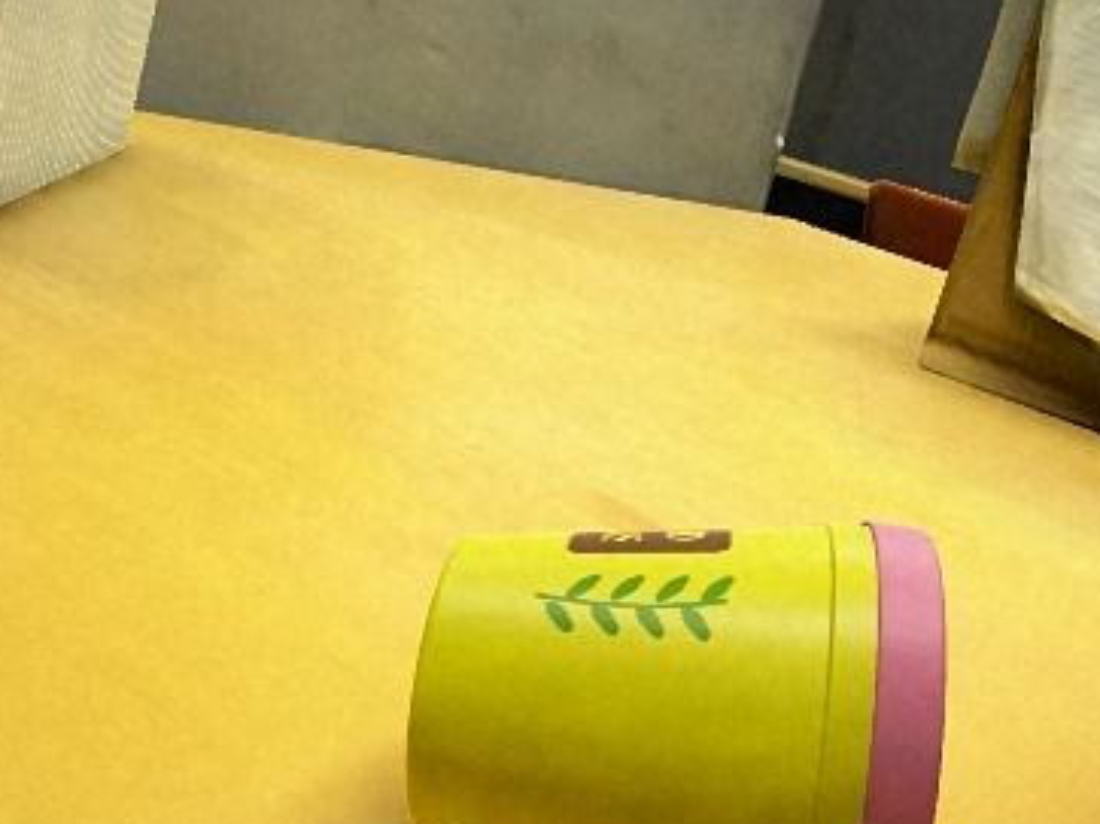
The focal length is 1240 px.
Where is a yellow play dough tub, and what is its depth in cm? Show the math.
Position in the image: (682, 658)
Edges: (413, 681), (872, 738)
Size in pixels = √((872 - 413)² + (738 - 681)²) = 463 px
True size ≈ 5.0 cm
Depth = focal length · true size / size in pixels = 1240 · 5.0 / 463 = 13.4 cm
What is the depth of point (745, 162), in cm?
118.5
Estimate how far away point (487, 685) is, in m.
0.134
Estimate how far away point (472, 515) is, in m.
0.256
